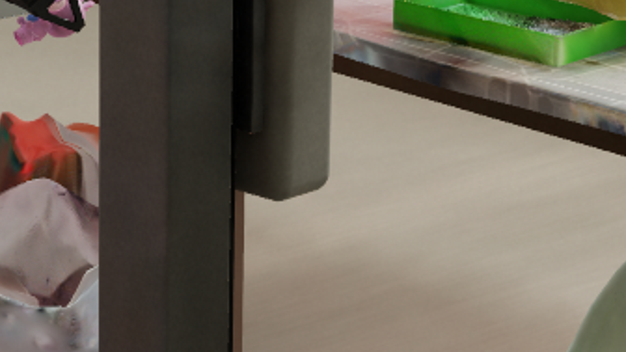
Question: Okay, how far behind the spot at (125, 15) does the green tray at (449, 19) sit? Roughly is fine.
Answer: About 0.5 m.

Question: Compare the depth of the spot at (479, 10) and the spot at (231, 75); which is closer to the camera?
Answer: The spot at (231, 75).

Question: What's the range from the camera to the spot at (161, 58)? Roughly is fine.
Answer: About 3.1 m.

